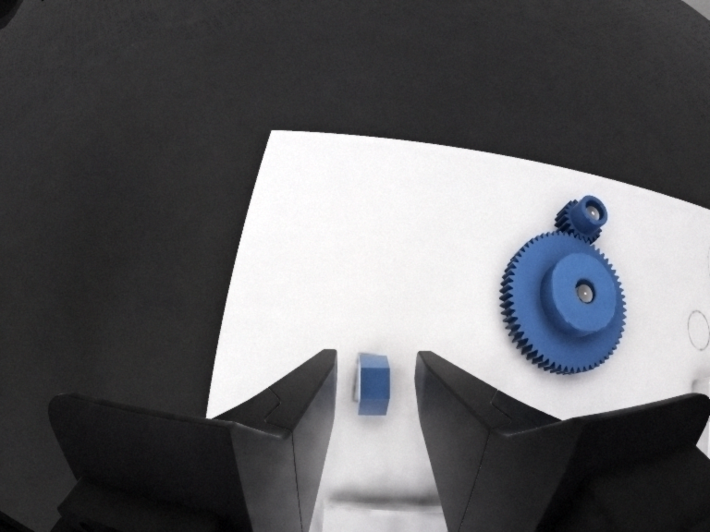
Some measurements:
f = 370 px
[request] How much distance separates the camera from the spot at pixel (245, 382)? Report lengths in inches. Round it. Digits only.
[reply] 5
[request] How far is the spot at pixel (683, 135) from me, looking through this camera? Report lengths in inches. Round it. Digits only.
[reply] 8
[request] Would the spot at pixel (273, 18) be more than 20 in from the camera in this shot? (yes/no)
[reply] no
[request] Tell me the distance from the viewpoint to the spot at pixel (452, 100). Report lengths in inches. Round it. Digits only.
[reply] 8
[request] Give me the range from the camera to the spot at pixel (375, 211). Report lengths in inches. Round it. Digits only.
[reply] 6
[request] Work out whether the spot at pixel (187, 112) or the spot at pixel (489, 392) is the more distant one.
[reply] spot at pixel (187, 112)
